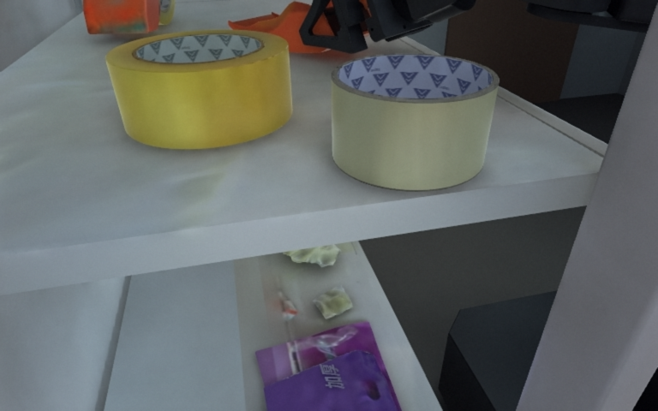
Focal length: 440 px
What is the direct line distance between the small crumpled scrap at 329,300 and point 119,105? 509mm
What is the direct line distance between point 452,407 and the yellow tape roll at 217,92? 1056mm
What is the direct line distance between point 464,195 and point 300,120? 127mm
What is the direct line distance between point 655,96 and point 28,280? 274mm
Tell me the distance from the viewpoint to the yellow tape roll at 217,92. 243mm
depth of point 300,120 294mm
